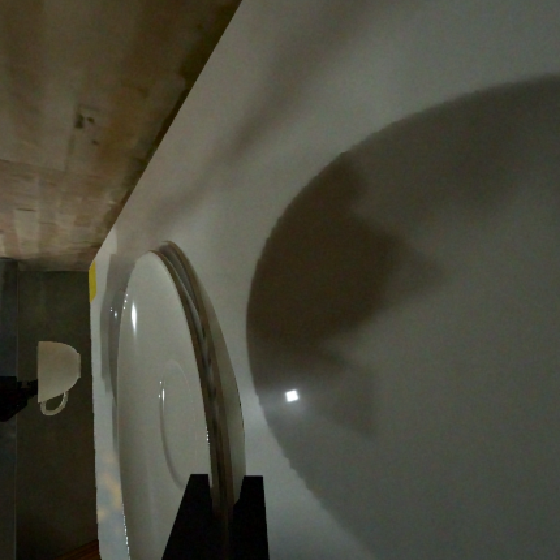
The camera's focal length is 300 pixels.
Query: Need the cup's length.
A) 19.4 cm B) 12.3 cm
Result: B
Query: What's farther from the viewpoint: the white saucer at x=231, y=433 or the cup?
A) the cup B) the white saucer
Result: A
